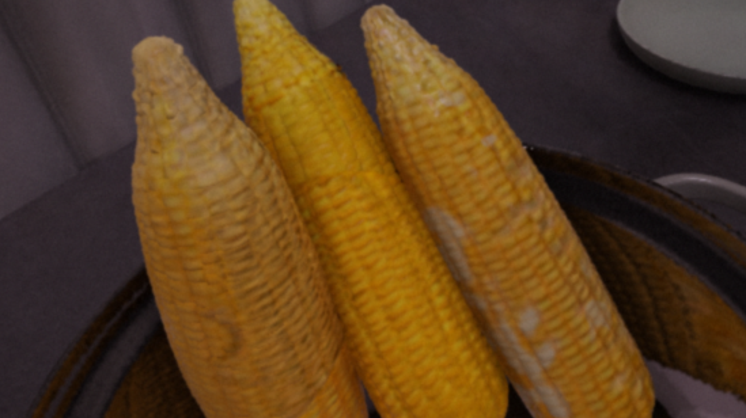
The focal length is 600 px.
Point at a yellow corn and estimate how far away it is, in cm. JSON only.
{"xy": [186, 202], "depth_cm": 15.8}
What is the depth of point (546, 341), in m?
0.21
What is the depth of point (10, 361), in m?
0.35
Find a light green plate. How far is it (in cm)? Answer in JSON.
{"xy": [696, 26], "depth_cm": 58.0}
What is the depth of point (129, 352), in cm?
20.0
